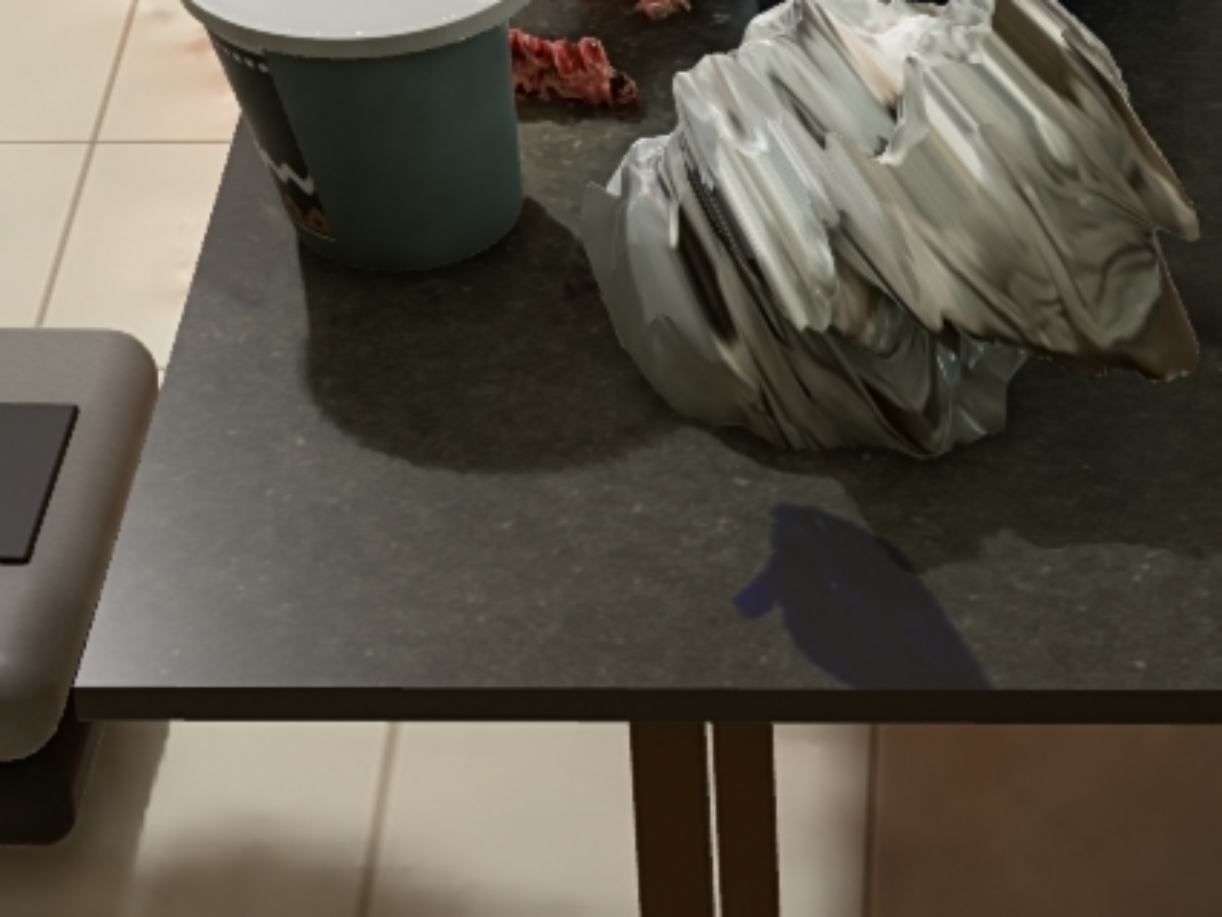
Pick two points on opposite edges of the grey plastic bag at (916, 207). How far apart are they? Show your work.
True size ≈ 32.3 cm
Opposite edges: (607, 307), (1147, 134)
Size in the image = √((1147 − 607)² + (307 − 134)²) = 567 px
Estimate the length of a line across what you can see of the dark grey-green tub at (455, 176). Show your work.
True size ≈ 15.0 cm
Opposite edges: (259, 149), (517, 142)
Size in the image = √((517 − 259)² + (149 − 142)²) = 258 px
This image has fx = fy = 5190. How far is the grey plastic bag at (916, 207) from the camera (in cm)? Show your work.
Distance = focal length × true size ÷ size in the image = 5190 × 32.3 ÷ 567 = 295.7 cm
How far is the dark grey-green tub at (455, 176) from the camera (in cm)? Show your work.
Distance = focal length × true size ÷ size in the image = 5190 × 15.0 ÷ 258 = 301.7 cm
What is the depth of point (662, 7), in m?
3.241
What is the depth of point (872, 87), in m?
2.889
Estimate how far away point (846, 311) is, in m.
2.798
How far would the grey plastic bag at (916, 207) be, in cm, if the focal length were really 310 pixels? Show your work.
Distance = focal length × true size ÷ size in the image = 310 × 32.3 ÷ 567 = 17.7 cm
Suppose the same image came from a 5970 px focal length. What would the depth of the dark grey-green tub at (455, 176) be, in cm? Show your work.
Distance = focal length × true size ÷ size in the image = 5970 × 15.0 ÷ 258 = 347.1 cm
